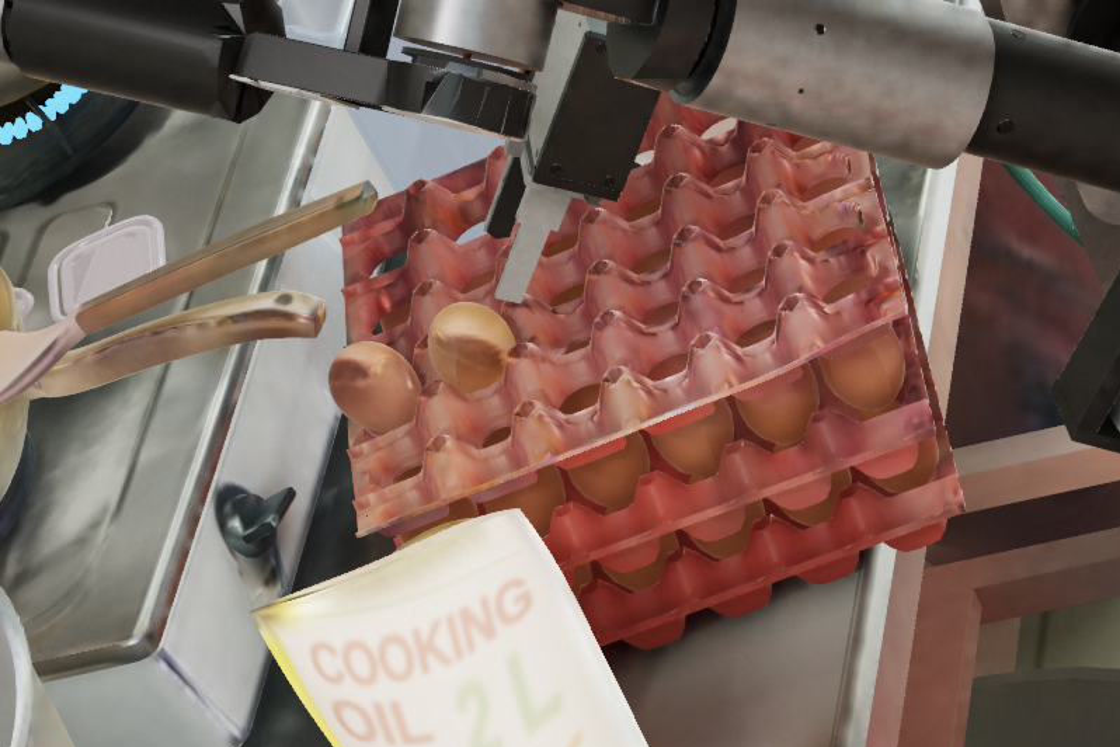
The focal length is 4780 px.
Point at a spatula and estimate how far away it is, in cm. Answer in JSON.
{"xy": [240, 250], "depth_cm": 233.8}
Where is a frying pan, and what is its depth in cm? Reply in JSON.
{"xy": [129, 344], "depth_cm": 238.7}
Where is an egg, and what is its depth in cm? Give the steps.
Location: (470, 332)
Endpoints: (453, 386), (483, 306)
Size in pixels = √((483 - 453)² + (386 - 306)²) = 85 px
Actual size ≈ 4.3 cm
Distance from the camera = focal length × actual size / size in pixels = 4780 × 4.3 / 85 = 241.8 cm
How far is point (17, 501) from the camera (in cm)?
253.1
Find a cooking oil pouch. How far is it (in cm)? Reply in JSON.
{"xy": [469, 708], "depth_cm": 211.1}
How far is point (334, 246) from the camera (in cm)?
270.6
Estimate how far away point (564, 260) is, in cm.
246.8
